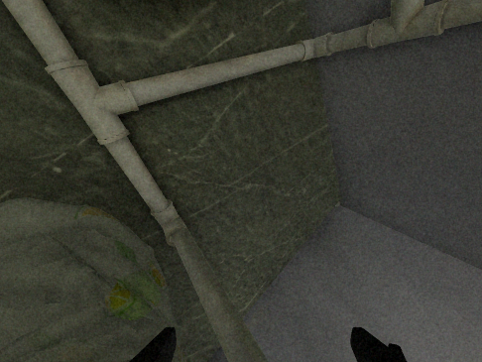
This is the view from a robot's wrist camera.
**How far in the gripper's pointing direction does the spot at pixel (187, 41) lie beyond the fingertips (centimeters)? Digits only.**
21

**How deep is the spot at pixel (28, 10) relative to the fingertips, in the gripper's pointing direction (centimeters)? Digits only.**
11

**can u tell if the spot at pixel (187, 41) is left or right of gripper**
left

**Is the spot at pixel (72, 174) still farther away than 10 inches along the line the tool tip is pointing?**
no

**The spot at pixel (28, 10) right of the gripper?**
no

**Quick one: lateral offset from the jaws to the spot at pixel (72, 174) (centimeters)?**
left by 21

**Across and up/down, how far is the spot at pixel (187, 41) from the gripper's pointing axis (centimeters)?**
left by 8, up by 21

